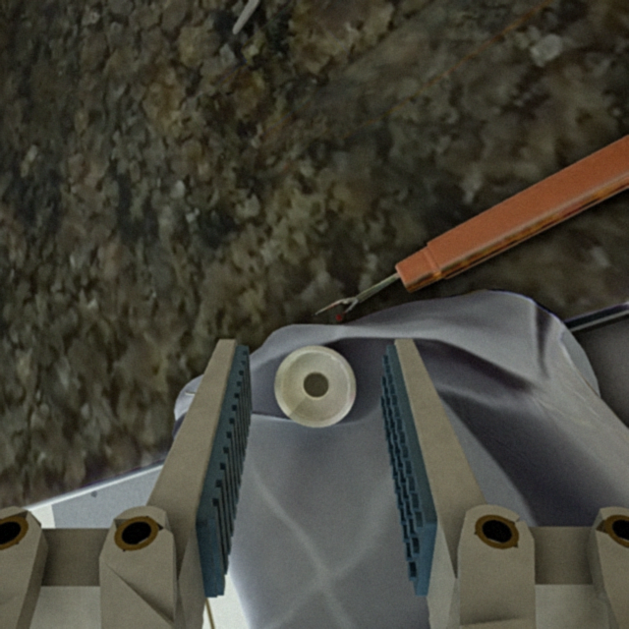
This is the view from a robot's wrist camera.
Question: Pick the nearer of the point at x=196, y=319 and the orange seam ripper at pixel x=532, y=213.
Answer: orange seam ripper at pixel x=532, y=213

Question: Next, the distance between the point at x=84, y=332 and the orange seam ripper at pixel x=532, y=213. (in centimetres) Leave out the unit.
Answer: 20.2

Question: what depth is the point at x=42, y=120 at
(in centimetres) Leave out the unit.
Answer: 29.7

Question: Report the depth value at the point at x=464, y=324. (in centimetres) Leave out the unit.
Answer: 19.2

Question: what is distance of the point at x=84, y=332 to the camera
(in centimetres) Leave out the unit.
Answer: 27.0

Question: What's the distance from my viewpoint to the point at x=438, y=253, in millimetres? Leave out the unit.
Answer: 208

